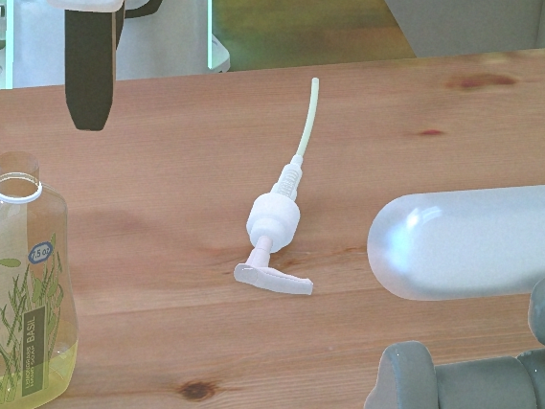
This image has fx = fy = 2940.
### Depth-wise, which is further back, point x=221, y=79 or the clear bottle located at x=22, y=366?
point x=221, y=79

### Depth-wise, which is further back, point x=204, y=29 or point x=63, y=403?
point x=204, y=29

### Depth-wise, which is further back, point x=519, y=3 or point x=202, y=330?
point x=519, y=3

### Depth-wise, which is further back, point x=334, y=132 or point x=177, y=68?
point x=177, y=68

### What is the Euclidean distance between point x=63, y=403 and point x=221, y=79? I need it in m.
0.34

### From the clear bottle located at x=22, y=366, how far is point x=177, y=68? I need it in m.
0.57

### How far is point x=519, y=3 located from point x=334, y=132? I need it in m.
1.00

